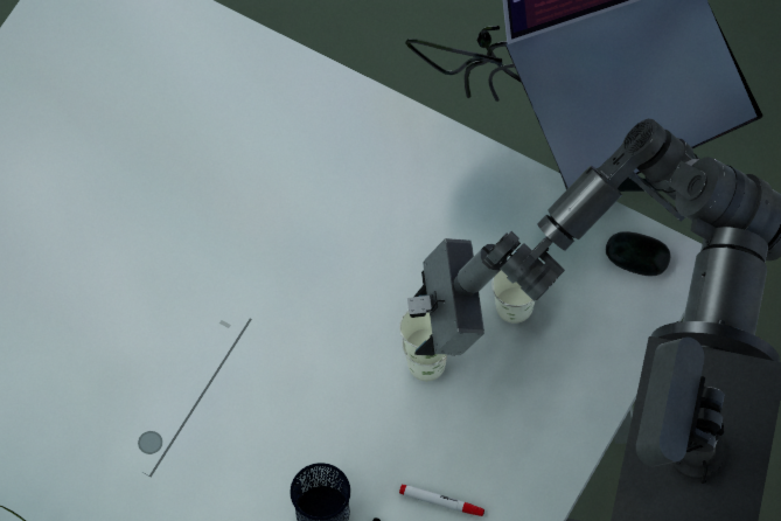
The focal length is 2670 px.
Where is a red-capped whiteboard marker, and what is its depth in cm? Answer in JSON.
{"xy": [451, 505], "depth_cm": 409.0}
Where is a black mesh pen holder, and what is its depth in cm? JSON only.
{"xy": [328, 504], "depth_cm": 411.2}
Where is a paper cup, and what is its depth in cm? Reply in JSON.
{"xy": [426, 370], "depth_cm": 413.5}
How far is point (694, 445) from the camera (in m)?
3.13
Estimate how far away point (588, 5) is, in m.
4.25
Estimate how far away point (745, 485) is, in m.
3.25
